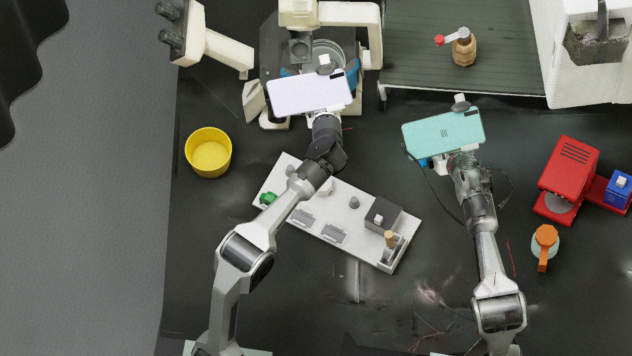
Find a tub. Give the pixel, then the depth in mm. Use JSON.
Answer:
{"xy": [205, 145], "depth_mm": 4707}

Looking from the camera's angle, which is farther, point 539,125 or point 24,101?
point 24,101

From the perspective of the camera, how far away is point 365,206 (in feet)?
15.230

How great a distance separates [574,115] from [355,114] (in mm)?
458

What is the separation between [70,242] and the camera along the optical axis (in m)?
5.426

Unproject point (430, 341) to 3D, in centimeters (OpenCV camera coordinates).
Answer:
(23.1, 32.9, 453.8)

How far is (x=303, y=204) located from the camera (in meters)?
4.649

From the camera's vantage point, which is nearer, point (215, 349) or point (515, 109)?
point (215, 349)

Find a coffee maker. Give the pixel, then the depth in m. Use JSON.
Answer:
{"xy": [571, 170], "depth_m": 4.509}

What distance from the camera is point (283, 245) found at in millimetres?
4626

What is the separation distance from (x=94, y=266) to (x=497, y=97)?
1.192 m

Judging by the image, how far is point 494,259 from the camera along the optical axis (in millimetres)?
4117

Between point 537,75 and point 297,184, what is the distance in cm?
62.4

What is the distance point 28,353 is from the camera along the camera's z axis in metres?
5.326

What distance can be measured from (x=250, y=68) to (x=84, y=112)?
1.051 metres

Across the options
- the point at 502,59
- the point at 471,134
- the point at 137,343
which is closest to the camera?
the point at 471,134

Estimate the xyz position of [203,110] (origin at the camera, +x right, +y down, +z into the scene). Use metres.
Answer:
(-0.238, -0.142, 4.749)

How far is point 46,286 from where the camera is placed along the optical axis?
5387 mm

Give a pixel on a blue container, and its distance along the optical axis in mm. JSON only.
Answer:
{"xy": [611, 196], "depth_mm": 4574}

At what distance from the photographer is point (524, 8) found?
4619 mm
